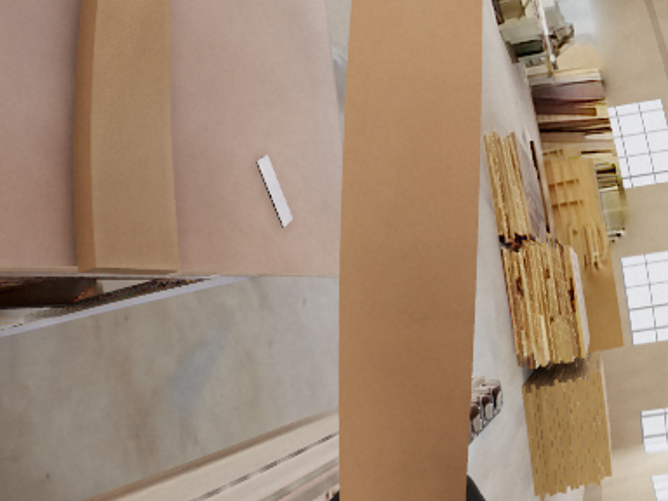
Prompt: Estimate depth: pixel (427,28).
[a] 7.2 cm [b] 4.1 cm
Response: [a] 7.2 cm

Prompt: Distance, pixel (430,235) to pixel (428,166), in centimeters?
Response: 0.9 cm.

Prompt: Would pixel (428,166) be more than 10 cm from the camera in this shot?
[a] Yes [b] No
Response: [b] No

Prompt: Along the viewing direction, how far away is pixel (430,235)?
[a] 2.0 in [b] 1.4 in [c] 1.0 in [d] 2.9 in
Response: [d] 2.9 in

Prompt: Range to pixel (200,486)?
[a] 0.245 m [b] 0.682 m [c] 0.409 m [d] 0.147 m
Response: [a] 0.245 m

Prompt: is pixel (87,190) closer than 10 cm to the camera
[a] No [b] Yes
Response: [a] No

